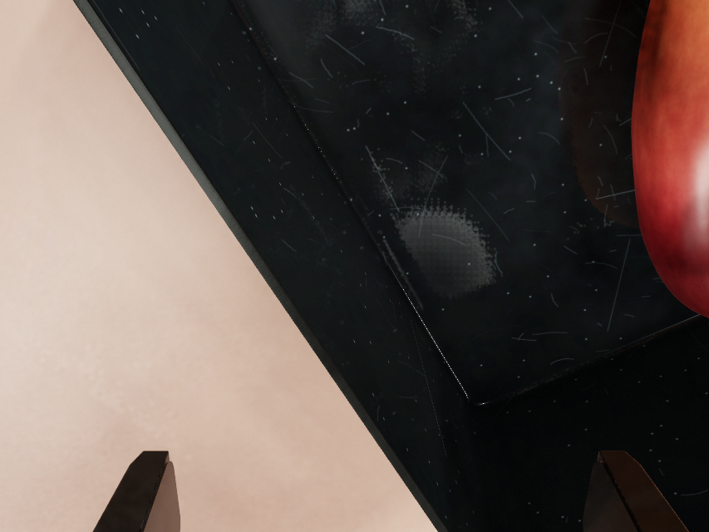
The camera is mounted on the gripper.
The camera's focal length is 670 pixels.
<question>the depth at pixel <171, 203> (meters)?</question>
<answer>0.235 m</answer>
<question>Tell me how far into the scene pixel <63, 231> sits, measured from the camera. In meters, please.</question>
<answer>0.240 m</answer>
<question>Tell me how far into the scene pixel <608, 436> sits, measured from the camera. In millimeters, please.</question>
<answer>229 mm</answer>
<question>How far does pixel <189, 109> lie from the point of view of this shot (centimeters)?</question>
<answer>13.5 cm</answer>
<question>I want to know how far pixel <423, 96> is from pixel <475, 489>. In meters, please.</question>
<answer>0.127 m</answer>
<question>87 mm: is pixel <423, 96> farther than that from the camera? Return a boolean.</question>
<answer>true</answer>
